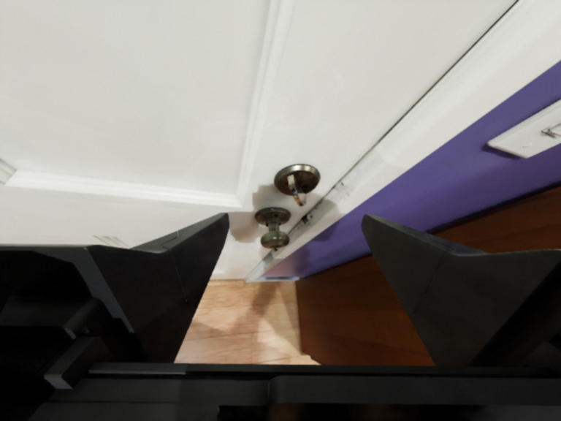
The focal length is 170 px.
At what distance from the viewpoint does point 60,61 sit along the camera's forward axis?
123 millimetres

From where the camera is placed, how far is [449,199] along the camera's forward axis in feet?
1.04

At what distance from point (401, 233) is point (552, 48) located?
15.9 cm

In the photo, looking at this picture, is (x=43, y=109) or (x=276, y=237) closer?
(x=43, y=109)

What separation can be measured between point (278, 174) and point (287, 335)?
1.13 m

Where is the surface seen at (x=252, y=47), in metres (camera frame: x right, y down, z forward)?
(-0.020, -0.116, 0.123)

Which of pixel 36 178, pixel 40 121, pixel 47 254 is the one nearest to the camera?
pixel 47 254

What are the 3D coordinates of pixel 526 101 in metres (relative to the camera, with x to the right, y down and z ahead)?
(0.223, -0.098, 0.156)

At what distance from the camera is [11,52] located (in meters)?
0.12

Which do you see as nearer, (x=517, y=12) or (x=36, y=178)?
(x=517, y=12)

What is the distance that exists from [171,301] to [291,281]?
120.4 centimetres

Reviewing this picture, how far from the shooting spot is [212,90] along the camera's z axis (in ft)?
0.48

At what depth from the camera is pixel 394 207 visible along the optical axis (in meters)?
0.33

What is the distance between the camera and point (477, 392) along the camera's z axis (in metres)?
0.03

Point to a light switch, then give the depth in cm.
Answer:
(521, 144), 19.2 cm

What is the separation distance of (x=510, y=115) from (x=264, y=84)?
24.0 centimetres

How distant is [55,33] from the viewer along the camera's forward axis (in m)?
0.11

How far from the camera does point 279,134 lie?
6.67 inches
